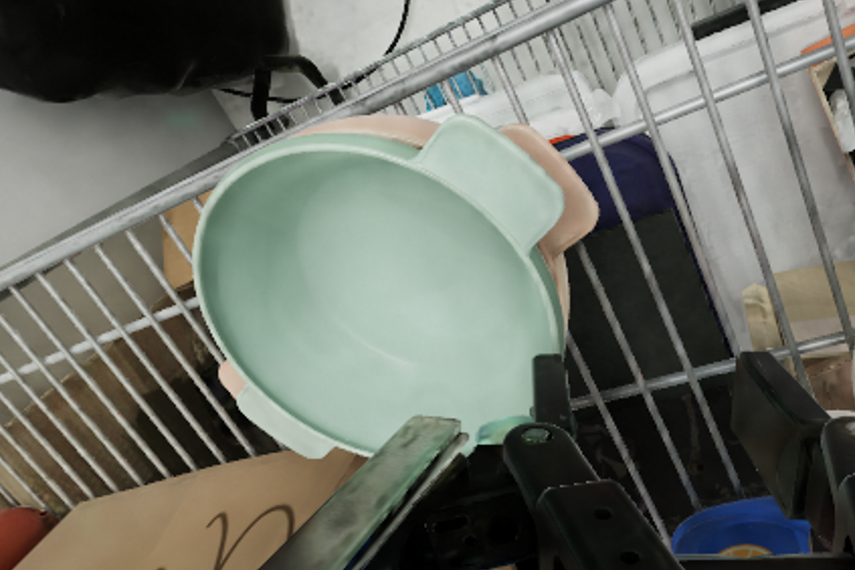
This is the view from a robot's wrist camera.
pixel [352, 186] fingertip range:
11.9 centimeters
